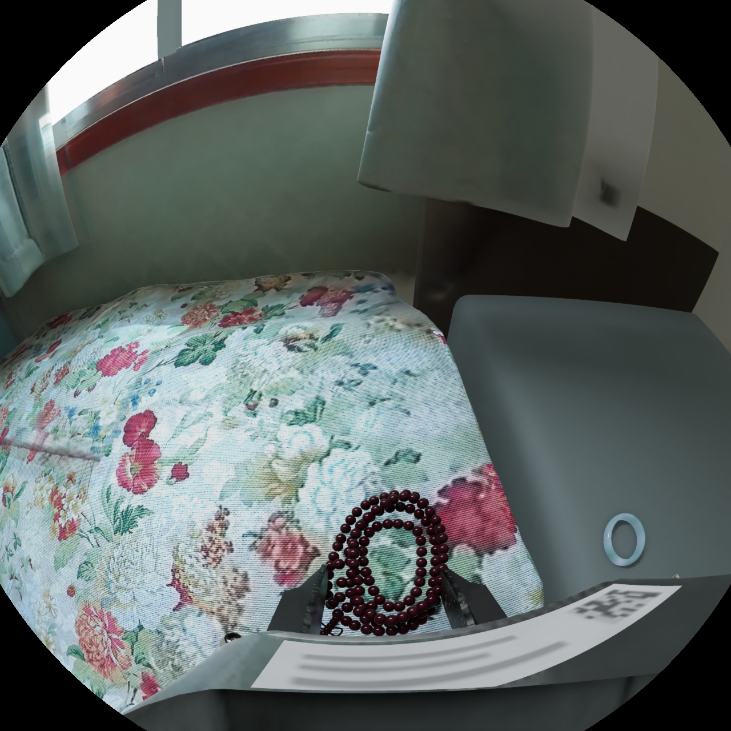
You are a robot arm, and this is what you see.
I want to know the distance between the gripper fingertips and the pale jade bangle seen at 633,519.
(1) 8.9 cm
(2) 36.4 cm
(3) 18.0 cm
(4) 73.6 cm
2

